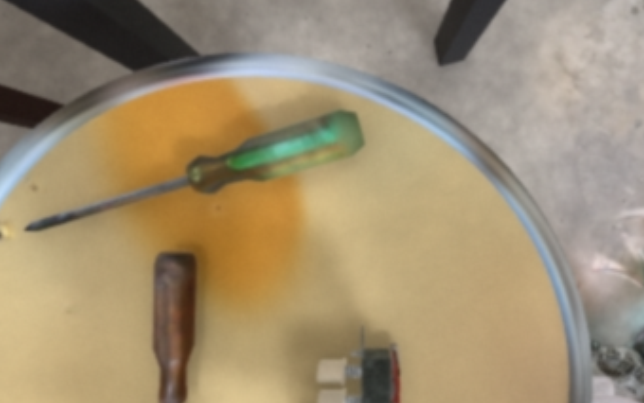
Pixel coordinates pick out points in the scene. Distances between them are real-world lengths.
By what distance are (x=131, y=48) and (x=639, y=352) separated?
105.1 centimetres

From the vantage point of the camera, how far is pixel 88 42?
1.375ft

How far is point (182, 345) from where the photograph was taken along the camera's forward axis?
0.188 meters

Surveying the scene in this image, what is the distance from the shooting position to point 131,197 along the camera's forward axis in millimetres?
194

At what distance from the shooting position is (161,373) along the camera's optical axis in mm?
190

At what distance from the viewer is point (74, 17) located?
1.236 feet

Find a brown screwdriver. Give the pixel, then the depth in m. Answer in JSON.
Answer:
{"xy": [177, 313], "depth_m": 0.186}

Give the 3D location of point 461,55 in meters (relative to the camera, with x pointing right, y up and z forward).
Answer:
(0.282, 0.282, 0.689)

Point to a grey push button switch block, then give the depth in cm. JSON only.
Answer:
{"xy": [379, 385], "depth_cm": 17.5}

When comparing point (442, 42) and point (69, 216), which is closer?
point (69, 216)

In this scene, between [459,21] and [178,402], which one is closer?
[178,402]

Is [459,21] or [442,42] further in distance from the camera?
[442,42]

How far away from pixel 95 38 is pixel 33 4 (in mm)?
66

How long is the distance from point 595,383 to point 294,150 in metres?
0.832

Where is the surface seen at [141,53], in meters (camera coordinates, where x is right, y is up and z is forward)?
(-0.206, 0.169, 0.461)

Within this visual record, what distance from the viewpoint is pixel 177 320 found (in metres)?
0.186

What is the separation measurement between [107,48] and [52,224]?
30.9cm

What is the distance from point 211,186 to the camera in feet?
0.606

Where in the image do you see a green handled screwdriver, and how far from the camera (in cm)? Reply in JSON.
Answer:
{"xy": [317, 148], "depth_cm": 17.3}

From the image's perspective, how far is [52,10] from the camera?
0.361m
